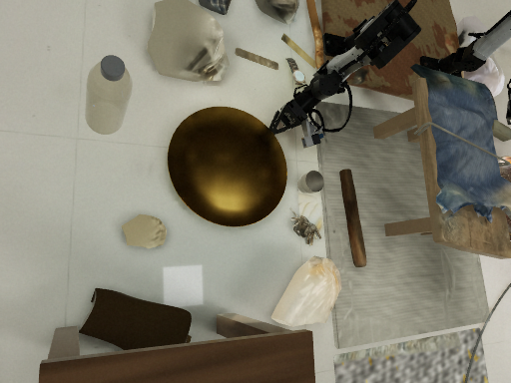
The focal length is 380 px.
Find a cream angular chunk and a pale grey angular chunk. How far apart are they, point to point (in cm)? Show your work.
Cream angular chunk: at (311, 300), depth ≈ 99.3 cm
Pale grey angular chunk: at (180, 55), depth ≈ 100.4 cm
Difference across the image ≈ 72.8 cm
Depth difference = 100.4 - 99.3 = 1.1 cm
Distance = √(difference across the image² + depth difference²) = √(72.8² + 1.1²) = 72.8 cm
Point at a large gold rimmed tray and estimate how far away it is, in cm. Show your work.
Pixel: (233, 142)
Opposite edges: (167, 167), (287, 167)
Size in pixels = 287 - 167 = 120 px
True size ≈ 33.5 cm
Distance = focal length · true size / size in pixels = 380 · 33.5 / 120 = 106.1 cm
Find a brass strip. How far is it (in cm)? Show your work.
Pixel: (305, 58)
Opposite edges: (282, 35), (316, 66)
Size in pixels = √((316 - 282)² + (66 - 35)²) = 46 px
True size ≈ 14.6 cm
Distance = focal length · true size / size in pixels = 380 · 14.6 / 46 = 120.6 cm
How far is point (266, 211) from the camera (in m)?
1.039
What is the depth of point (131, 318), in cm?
79.9
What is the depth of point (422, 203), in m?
1.328
